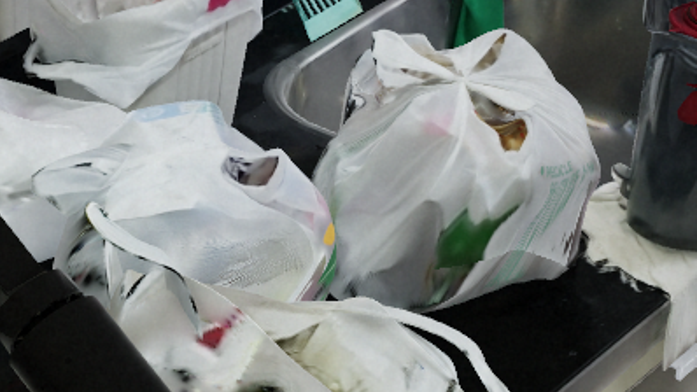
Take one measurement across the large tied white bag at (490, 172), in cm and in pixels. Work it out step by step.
Physical span ≈ 23.2 cm
Edges: (313, 170), (600, 174)
Span in the image = √((600 − 313)² + (174 − 170)²) = 287 px
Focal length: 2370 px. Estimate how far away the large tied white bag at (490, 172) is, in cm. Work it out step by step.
Depth = focal length × physical span ÷ span in the image = 2370 × 23.2 ÷ 287 = 191.6 cm
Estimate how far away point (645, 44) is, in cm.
254.6
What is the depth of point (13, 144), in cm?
200.8
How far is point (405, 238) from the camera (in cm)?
189.3
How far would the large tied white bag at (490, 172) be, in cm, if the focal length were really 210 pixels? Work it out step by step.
Depth = focal length × physical span ÷ span in the image = 210 × 23.2 ÷ 287 = 17.0 cm
